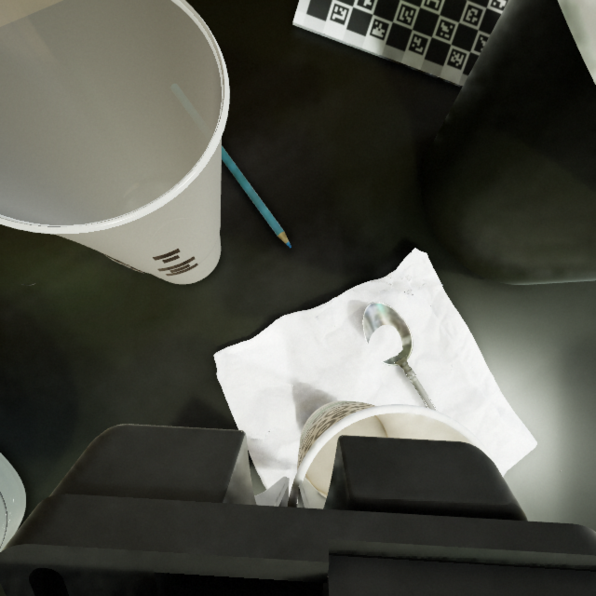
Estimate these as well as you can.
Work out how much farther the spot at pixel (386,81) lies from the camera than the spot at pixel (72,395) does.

0.075m.

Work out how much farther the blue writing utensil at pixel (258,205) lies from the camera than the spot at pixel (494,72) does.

0.100m.

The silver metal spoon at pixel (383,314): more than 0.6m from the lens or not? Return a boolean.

False

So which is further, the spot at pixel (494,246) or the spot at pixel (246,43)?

The spot at pixel (246,43).

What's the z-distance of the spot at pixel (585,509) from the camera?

0.282m.

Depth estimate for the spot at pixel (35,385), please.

0.251m.

